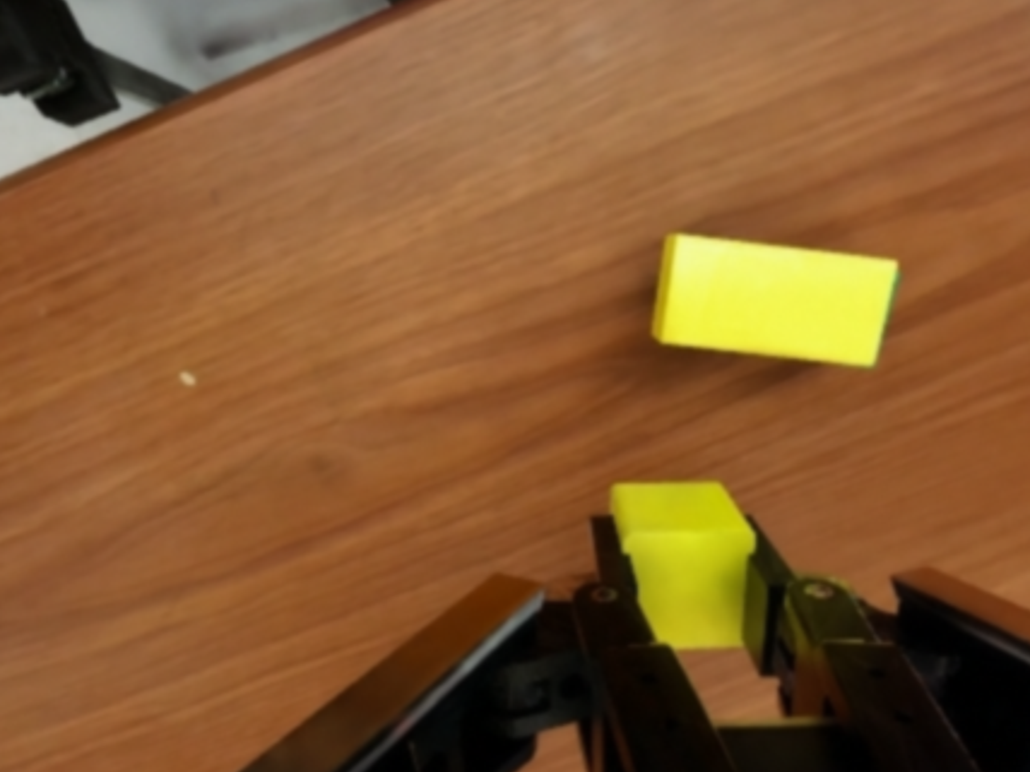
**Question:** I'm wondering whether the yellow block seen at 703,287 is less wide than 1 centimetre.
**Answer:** no

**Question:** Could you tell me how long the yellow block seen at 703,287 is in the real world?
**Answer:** I make the yellow block seen at 703,287 about 6.1 centimetres.

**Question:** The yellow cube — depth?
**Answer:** 14.7 centimetres.

